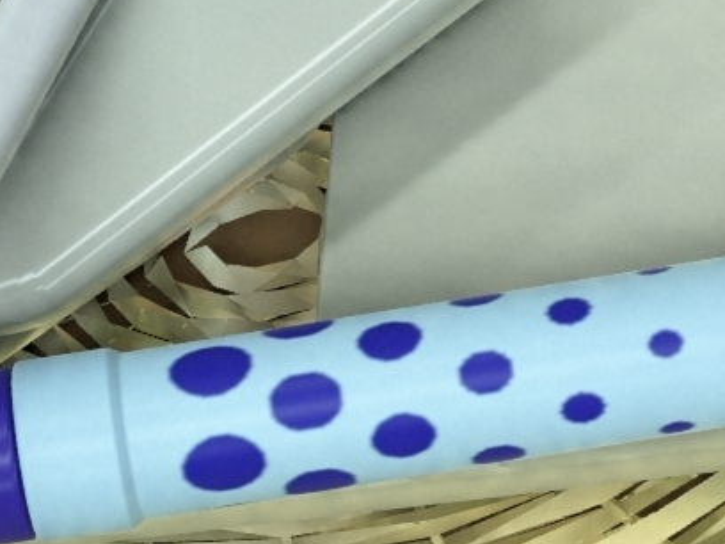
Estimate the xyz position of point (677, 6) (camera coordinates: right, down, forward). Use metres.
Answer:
(0.027, -0.023, 0.489)

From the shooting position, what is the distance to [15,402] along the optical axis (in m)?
0.463

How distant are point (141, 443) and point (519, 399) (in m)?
0.031

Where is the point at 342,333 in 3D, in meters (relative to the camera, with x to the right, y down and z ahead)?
(-0.002, 0.005, 0.465)

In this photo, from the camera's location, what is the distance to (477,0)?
47.9 centimetres

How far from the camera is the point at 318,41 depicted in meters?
0.473

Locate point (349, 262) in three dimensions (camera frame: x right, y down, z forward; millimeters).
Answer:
(-1, -1, 489)

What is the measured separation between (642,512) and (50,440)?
0.062m

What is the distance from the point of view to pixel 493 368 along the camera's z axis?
462 millimetres

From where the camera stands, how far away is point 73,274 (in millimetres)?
473

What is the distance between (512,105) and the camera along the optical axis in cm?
48.9

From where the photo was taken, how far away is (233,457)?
46.2 centimetres

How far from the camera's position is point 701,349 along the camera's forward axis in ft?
1.515

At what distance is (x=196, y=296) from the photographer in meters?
0.493

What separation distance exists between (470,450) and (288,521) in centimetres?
3.1
